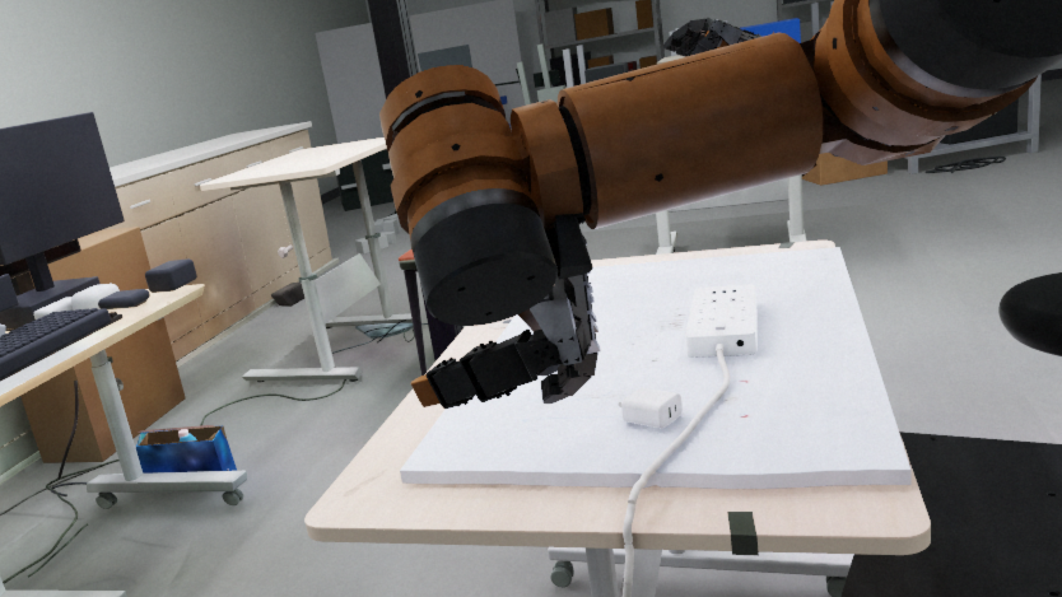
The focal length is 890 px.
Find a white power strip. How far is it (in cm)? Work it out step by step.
Position in the image: (725, 331)
Edges: (688, 320), (756, 320)
Span in the image = 756 - 688 = 68 px
Physical span ~ 8.6 cm
Depth = focal length * physical span / span in the image = 890 * 8.6 / 68 = 112.6 cm
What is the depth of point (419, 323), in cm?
309.7
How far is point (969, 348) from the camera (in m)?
2.61
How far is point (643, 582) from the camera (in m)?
1.31
